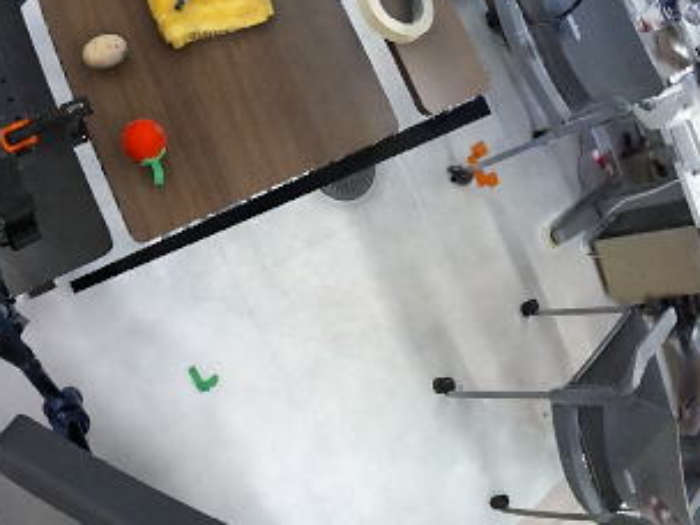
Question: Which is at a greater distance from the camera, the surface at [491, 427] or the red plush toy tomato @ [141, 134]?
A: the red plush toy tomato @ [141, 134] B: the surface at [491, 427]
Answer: B

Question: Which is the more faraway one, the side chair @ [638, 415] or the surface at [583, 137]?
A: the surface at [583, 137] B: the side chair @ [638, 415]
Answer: A

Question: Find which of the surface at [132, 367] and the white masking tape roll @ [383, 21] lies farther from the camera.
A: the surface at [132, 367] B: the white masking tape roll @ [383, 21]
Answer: A

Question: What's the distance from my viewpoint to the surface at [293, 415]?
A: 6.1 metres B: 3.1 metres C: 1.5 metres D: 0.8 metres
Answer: C

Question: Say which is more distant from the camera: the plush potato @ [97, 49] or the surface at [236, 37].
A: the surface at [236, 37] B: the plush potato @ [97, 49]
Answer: A

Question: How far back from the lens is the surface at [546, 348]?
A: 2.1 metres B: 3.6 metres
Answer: A

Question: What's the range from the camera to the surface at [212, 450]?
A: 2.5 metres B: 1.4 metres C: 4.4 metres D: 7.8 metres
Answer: B

